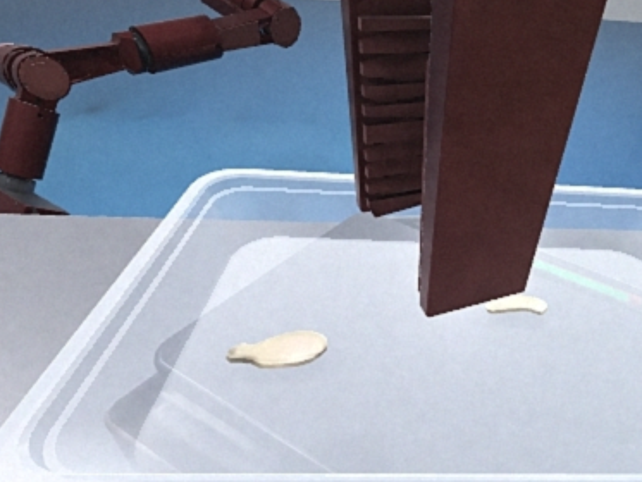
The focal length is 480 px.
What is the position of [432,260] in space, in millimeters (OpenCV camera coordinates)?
(20, 3, 78)

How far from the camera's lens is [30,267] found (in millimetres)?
405

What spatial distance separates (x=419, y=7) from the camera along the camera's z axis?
9.7 cm

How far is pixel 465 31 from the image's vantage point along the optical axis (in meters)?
0.057

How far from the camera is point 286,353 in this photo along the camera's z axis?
0.177 metres

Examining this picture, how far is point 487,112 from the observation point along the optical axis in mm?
64

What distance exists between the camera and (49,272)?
0.398 metres

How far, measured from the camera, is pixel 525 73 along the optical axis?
0.062 meters

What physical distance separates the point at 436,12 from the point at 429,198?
1.00 inches

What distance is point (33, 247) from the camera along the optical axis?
427 millimetres

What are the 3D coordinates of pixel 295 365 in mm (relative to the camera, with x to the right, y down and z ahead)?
(-5, 45, 175)

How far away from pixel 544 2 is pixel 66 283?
0.383 m

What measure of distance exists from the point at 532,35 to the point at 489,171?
0.019m

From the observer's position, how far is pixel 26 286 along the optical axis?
38.7 cm

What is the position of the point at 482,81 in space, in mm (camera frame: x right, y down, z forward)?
(22, -21, 61)
